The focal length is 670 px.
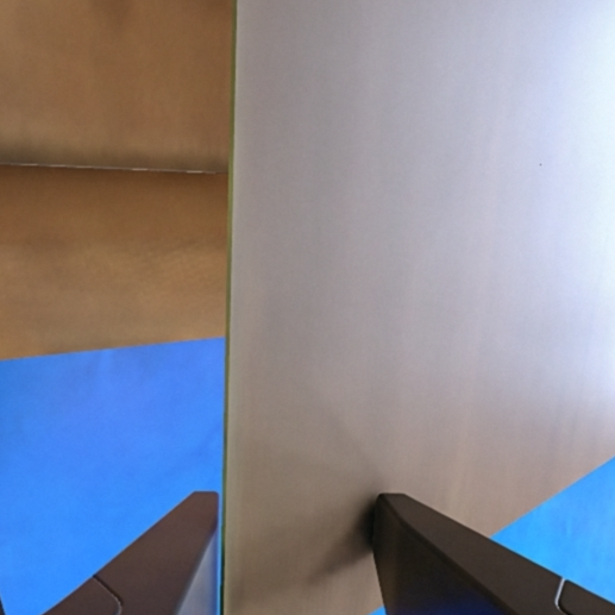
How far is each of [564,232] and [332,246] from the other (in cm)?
6.6

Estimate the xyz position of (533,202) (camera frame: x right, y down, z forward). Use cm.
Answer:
(3.9, -1.8, 12.2)

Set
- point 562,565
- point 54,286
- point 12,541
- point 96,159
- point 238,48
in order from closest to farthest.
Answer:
point 238,48
point 96,159
point 54,286
point 12,541
point 562,565

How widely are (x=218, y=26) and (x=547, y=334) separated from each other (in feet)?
0.318

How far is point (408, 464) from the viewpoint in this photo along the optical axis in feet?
0.358

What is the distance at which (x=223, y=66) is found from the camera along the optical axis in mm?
156

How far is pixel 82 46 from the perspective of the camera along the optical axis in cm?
13.7

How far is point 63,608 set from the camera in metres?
0.060

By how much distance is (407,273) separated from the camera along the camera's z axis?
9.9cm

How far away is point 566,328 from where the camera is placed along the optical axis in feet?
0.469

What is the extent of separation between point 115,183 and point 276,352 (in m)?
0.104

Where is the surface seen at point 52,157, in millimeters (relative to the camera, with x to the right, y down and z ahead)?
(-53, -31, 137)

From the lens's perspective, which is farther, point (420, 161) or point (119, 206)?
point (119, 206)

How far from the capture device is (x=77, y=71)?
5.40 inches

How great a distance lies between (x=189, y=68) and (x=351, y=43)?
79 millimetres

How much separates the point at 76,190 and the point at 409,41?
0.102 metres

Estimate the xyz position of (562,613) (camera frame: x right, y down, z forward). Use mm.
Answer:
(24, 29, 65)

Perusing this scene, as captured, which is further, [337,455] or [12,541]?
[12,541]

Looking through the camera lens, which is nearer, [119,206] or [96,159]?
[96,159]

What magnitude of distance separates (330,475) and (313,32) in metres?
0.057

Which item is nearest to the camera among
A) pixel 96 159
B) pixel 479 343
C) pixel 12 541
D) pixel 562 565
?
pixel 479 343

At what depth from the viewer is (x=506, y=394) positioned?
0.424 feet

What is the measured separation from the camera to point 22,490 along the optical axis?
78.6cm
